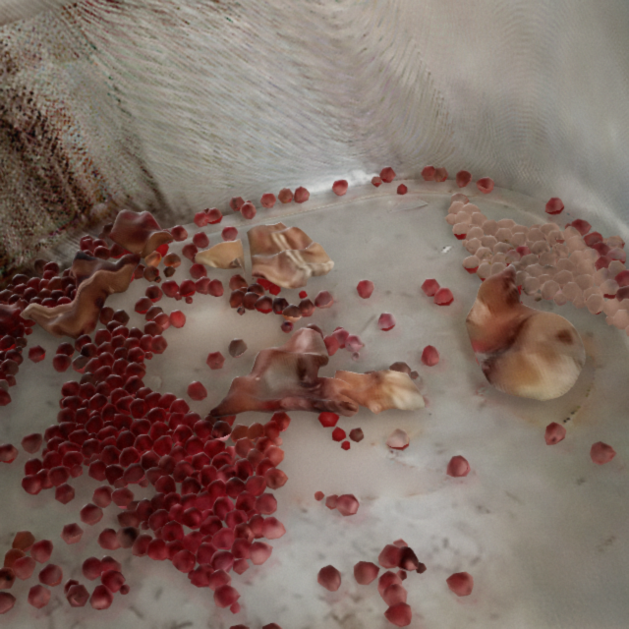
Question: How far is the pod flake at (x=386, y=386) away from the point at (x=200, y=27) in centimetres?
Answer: 11.3 centimetres

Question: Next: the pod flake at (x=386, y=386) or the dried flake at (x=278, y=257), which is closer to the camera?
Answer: the pod flake

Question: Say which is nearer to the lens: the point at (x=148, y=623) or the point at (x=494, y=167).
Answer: the point at (x=148, y=623)

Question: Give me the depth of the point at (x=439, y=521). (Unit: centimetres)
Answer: 19.5 centimetres

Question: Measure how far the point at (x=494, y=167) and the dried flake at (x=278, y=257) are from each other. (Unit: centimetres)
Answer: 7.2 centimetres

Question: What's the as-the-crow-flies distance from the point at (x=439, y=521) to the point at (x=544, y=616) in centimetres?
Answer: 2.9 centimetres

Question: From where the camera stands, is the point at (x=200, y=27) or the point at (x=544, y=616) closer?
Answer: the point at (x=544, y=616)

